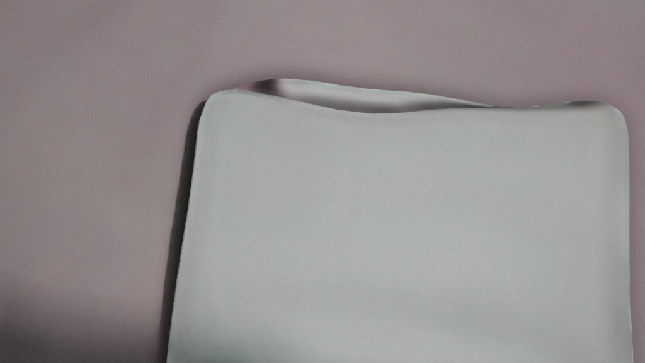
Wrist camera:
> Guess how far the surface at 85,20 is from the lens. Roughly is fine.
Looks like 7 inches.
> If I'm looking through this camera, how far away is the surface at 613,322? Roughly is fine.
I'd estimate 7 inches.
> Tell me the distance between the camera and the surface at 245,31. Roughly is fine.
I'd say 7 inches.
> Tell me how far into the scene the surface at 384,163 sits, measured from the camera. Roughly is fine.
Depth: 6 inches.
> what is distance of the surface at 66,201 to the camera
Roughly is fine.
Depth: 7 inches.
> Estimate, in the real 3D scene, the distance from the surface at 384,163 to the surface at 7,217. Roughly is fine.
Looks like 3 inches.
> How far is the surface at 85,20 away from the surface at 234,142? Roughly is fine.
Roughly 2 inches.
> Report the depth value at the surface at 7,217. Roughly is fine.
I'd estimate 6 inches.
